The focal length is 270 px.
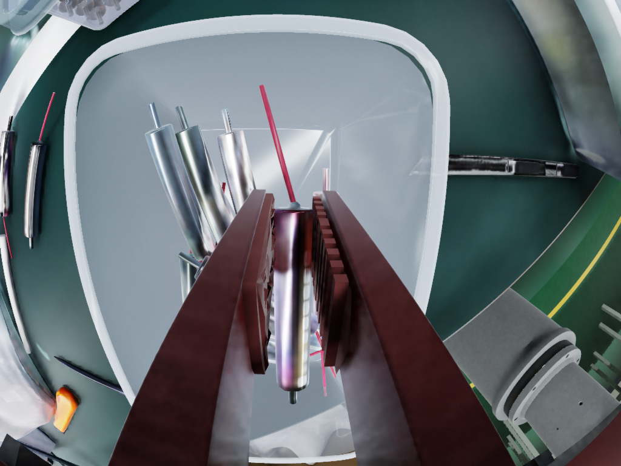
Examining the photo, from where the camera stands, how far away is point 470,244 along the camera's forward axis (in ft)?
0.453

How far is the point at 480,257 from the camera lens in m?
0.141

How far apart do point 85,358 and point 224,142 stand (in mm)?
198

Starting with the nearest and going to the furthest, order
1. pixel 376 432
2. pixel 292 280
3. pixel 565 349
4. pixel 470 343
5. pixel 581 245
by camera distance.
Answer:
pixel 376 432
pixel 292 280
pixel 565 349
pixel 470 343
pixel 581 245

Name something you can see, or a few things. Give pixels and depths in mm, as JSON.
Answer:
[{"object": "silver cylinder", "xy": [290, 259], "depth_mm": 71}]

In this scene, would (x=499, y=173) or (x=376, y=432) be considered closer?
(x=376, y=432)

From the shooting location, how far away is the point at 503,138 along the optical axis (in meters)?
0.123

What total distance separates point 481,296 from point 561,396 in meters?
0.227

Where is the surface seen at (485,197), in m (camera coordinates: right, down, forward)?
(0.101, -0.020, 0.131)

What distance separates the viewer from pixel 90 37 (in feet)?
0.287

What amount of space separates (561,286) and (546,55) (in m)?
1.770

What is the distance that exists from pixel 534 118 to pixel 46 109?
0.309 meters

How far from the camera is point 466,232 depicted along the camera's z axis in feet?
0.445

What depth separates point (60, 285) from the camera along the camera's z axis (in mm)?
124

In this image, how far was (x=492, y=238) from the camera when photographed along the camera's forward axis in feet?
0.454

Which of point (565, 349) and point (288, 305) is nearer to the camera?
point (288, 305)

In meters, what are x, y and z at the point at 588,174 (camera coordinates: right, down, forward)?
(0.233, -0.049, 0.134)

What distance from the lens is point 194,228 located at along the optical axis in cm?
10.5
